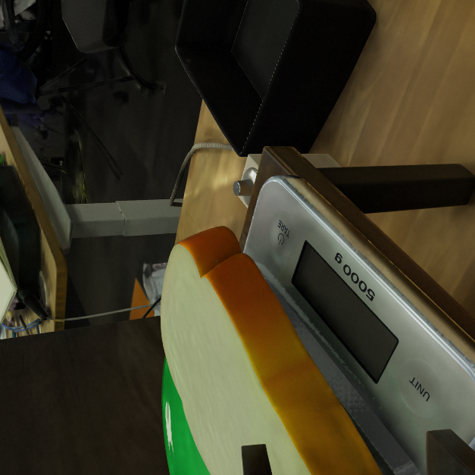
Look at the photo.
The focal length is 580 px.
Say the move that gets the fingers lined up with the bread slice.
a) left by 3 centimetres and up by 1 centimetre
b) right by 3 centimetres and up by 1 centimetre

a)

Lateral offset direction of the spot at pixel [264, 263] relative to the TCP: left or right?
a) right
b) left

b)

By how much should the gripper move forward to bring its tips level with the bread slice?
a) 8 centimetres
b) 5 centimetres
c) 3 centimetres

b)

Are my finger tips less than 2.7 centimetres off from the spot at pixel [361, 474]?
a) Yes
b) No

a)

How far does the hand need to go straight ahead to be even with the spot at pixel [264, 263]?
a) 8 centimetres
b) 12 centimetres

b)

